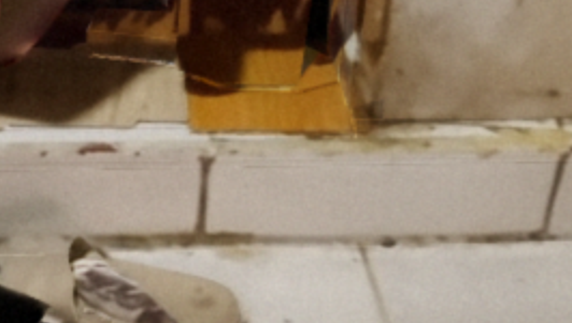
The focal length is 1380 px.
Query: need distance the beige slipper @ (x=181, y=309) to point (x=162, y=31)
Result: Roughly 271 millimetres
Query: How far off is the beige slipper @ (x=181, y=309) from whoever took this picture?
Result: Roughly 1113 millimetres
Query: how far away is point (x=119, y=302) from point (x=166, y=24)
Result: Roughly 292 millimetres
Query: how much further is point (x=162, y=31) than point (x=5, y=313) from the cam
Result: Roughly 217 millimetres
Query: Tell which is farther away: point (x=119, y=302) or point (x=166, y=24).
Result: Point (x=166, y=24)
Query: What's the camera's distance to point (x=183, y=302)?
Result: Roughly 1119 millimetres
